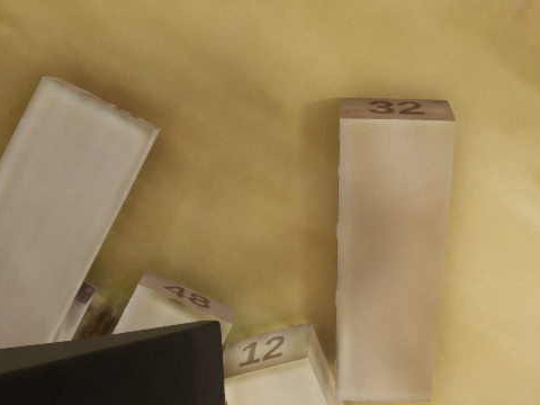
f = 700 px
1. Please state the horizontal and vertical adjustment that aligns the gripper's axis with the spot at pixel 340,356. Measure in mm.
8 to the left, then 23 down
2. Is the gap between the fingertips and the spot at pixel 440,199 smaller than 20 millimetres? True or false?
False
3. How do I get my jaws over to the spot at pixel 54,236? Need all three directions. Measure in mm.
60 to the left, then 9 up, then 32 forward
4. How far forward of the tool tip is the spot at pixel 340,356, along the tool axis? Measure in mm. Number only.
47
